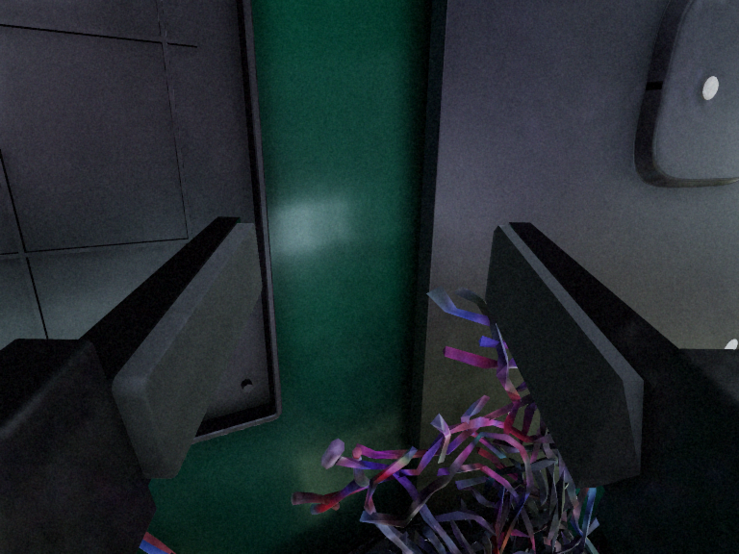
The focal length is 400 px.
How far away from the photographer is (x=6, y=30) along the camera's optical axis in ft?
0.26

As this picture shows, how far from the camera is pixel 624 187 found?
0.16 meters

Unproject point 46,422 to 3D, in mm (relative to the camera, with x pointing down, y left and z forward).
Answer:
(11, 24, 29)

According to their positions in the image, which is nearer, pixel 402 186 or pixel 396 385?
pixel 402 186

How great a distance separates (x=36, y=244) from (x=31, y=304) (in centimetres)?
1.4

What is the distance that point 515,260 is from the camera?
64 mm

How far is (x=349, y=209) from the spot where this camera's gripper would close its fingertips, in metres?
0.06

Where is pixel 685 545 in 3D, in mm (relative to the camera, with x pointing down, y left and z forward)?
(22, -26, 33)

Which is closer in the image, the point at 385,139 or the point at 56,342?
the point at 56,342

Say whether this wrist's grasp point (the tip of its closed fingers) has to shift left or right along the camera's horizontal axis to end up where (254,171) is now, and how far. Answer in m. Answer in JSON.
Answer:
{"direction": "left", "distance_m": 0.031}

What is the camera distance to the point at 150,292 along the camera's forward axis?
0.05m

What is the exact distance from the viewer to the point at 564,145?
0.14 metres

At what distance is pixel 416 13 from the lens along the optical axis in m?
0.13

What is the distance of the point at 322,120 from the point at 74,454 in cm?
11.0

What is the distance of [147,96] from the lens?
94mm

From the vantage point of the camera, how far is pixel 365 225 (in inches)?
5.46

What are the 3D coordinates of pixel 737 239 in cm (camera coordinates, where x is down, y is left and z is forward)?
(-1.8, -17.7, 19.2)

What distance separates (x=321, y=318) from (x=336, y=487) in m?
0.07

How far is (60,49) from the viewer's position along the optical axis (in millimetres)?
85

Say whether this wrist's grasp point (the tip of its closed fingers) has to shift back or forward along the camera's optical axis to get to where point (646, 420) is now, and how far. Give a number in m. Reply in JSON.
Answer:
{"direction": "back", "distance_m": 0.039}

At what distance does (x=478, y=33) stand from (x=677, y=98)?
0.08 meters

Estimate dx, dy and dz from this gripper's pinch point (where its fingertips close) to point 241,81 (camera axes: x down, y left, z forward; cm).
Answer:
(-4.7, 3.4, 2.5)

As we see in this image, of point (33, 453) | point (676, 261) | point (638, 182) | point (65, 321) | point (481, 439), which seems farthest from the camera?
point (676, 261)

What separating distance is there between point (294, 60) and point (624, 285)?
15.9cm

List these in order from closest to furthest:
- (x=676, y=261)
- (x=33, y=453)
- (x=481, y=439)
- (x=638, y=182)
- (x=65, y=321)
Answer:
1. (x=33, y=453)
2. (x=65, y=321)
3. (x=481, y=439)
4. (x=638, y=182)
5. (x=676, y=261)

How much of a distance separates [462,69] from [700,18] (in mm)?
91

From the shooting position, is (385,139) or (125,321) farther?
(385,139)
